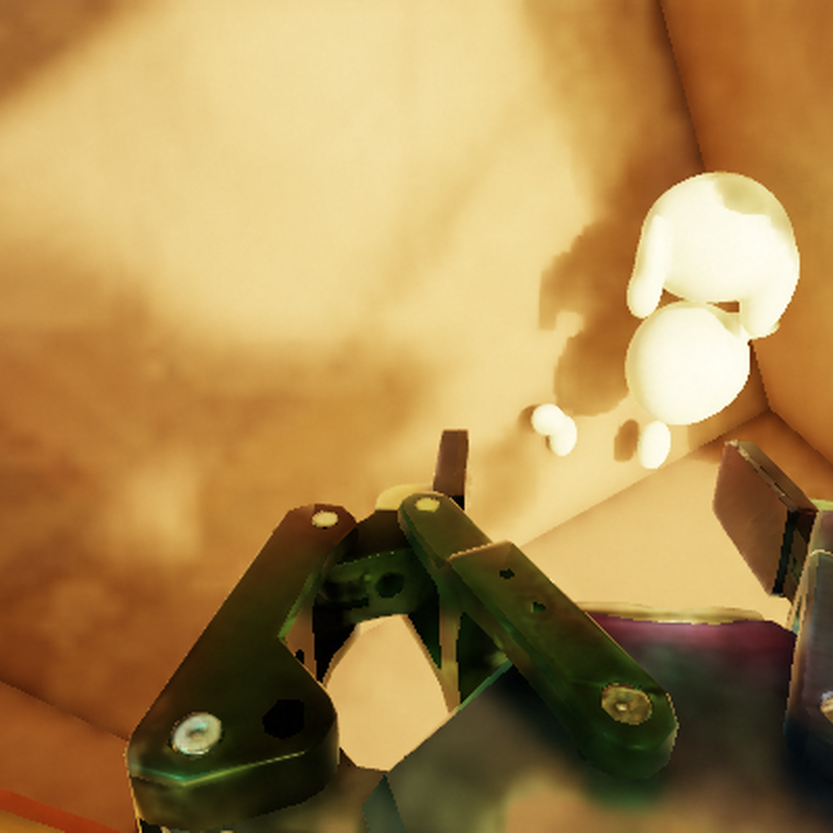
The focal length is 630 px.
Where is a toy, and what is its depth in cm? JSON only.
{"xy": [692, 221], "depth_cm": 18.1}
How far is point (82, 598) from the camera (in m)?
0.29
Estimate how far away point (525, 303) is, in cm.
25.5
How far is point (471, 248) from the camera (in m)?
0.24
